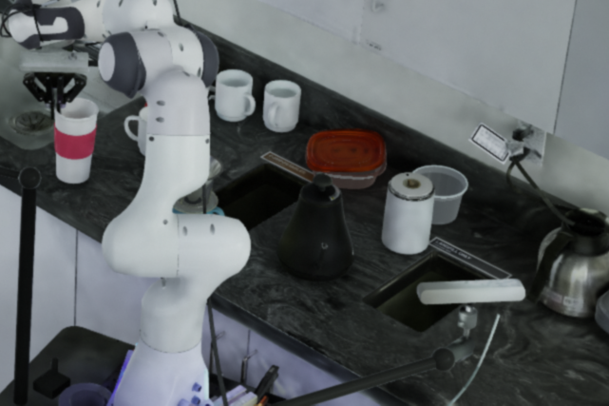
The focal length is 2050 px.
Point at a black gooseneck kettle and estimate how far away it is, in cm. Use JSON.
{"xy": [331, 258], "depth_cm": 393.9}
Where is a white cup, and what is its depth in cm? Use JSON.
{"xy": [74, 125], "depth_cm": 412.9}
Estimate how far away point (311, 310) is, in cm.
388.3
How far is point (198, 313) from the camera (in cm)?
359.2
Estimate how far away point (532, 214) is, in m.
4.099
